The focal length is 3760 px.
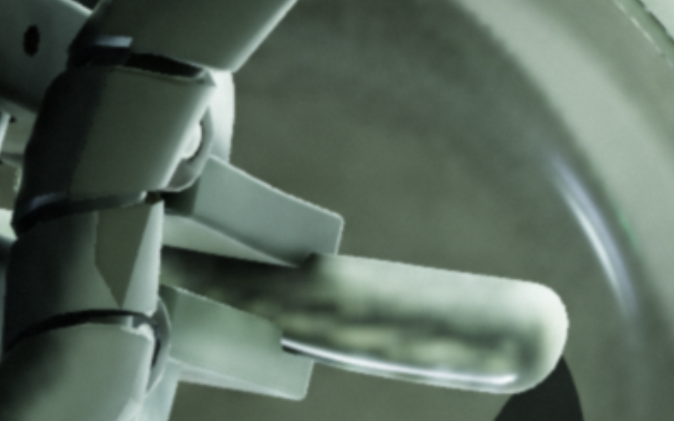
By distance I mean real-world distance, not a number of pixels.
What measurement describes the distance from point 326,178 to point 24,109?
0.248 m

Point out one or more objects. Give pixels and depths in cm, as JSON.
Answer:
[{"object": "utensil", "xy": [450, 337], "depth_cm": 40.0}]

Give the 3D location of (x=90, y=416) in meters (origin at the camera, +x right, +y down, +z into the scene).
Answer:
(-0.022, 0.018, 0.330)

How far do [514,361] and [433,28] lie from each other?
20.0 centimetres

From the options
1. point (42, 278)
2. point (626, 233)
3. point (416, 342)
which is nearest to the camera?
point (42, 278)

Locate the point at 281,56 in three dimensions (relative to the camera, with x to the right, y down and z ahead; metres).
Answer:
(-0.009, -0.024, 0.596)

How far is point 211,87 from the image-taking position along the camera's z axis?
344 mm

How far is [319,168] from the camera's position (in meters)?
0.595

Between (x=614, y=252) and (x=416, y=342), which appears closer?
(x=416, y=342)

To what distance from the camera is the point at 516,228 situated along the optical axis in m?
0.595

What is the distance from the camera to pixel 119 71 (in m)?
0.339

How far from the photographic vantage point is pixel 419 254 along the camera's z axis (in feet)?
1.949

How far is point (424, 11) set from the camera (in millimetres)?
587

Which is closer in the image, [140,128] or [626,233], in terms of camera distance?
[140,128]

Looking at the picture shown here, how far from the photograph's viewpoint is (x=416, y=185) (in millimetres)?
595

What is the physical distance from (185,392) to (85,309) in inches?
10.10

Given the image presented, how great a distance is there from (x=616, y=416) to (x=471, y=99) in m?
0.055

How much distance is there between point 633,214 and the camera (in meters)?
0.585
